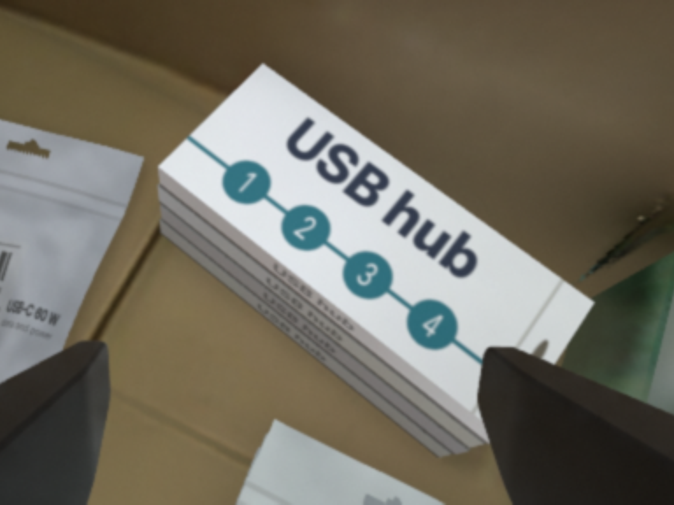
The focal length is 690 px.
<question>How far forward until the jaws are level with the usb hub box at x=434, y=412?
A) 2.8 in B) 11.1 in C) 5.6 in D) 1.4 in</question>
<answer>C</answer>
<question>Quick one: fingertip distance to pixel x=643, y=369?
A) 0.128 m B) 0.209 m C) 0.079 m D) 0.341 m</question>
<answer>B</answer>
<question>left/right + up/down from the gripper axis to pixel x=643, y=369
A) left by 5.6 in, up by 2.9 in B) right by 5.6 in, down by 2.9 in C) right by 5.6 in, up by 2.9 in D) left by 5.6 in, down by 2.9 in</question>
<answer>B</answer>
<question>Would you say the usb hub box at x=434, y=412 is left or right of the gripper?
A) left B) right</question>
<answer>B</answer>
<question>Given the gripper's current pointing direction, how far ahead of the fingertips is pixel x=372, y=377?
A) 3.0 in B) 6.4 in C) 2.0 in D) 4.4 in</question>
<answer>B</answer>
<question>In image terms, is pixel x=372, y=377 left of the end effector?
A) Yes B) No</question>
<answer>B</answer>
